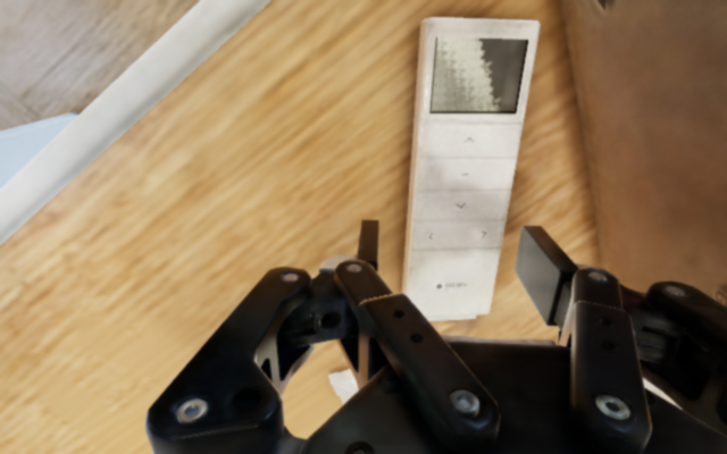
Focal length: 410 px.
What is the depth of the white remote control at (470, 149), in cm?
17.6
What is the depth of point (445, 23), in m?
0.143
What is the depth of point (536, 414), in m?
0.077
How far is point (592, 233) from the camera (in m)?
0.205
